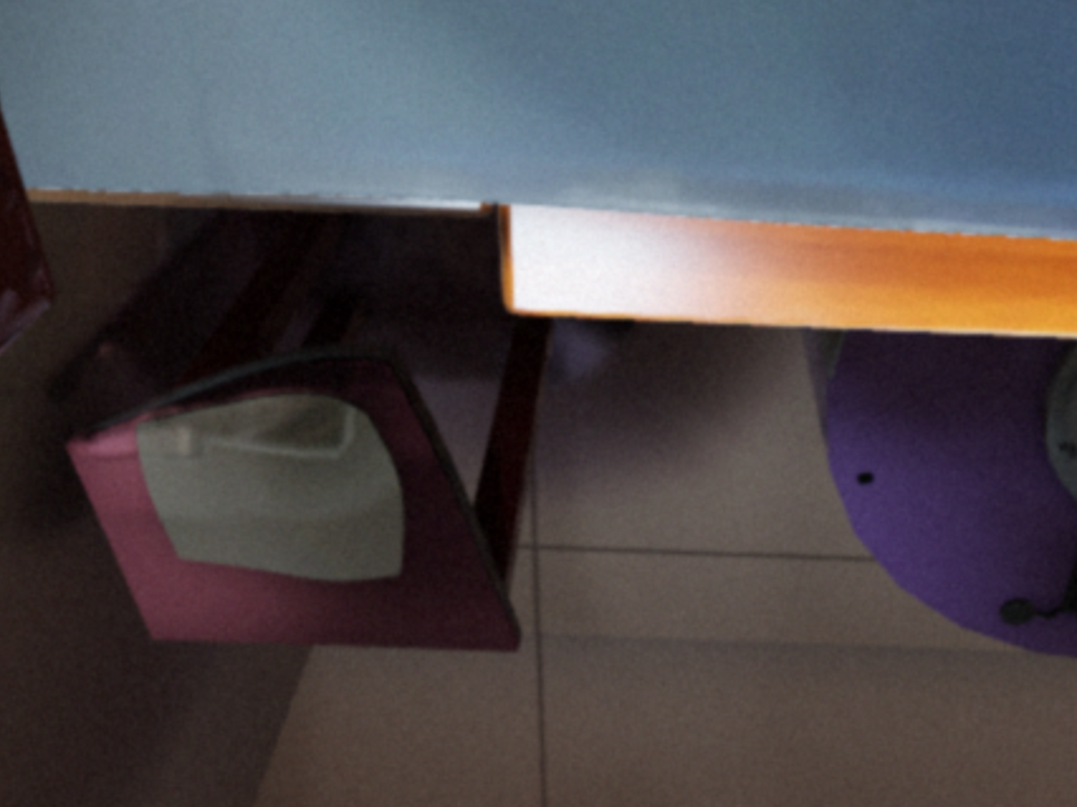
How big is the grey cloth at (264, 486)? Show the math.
Actual size: about 15.7 cm
Opposite edges: (146, 486), (401, 486)
Size in the image = 401 - 146 = 255 px
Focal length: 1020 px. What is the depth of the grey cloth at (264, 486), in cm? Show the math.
Distance from the camera = focal length * actual size / size in the image = 1020 * 15.7 / 255 = 62.8 cm
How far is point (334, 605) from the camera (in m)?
0.683
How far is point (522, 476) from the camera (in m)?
0.806
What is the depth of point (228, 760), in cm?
100.8
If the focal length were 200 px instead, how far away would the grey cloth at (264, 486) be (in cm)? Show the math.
Distance from the camera = focal length * actual size / size in the image = 200 * 15.7 / 255 = 12.3 cm
